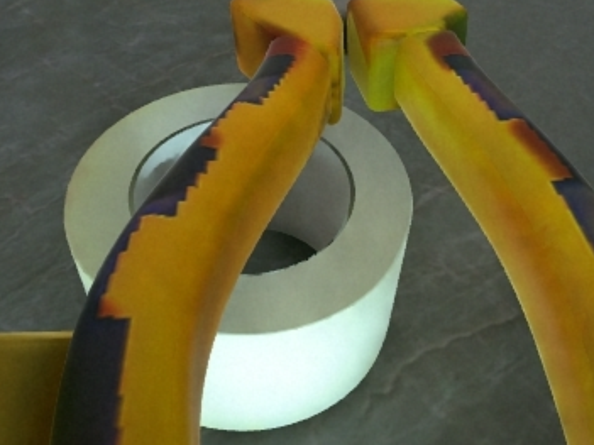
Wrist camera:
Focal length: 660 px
The range from the camera to the point at 251,141 is 79 millimetres.
The point at 68,215 and the point at 170,82 sit about 95 millimetres from each other.
The point at 466,175 lies at roughly 81 millimetres from the camera.
Between the point at 564,214 and the point at 68,215, the one that comes first in depth is the point at 564,214.
The distance between the lens and the point at 577,16 is 245 millimetres.
The depth of the point at 293,428 is 135 millimetres.
The point at 170,82 lies at roughly 208 millimetres from the camera.
The real-world distance between the point at 466,175 and the point at 251,141 is approximately 27 millimetres.
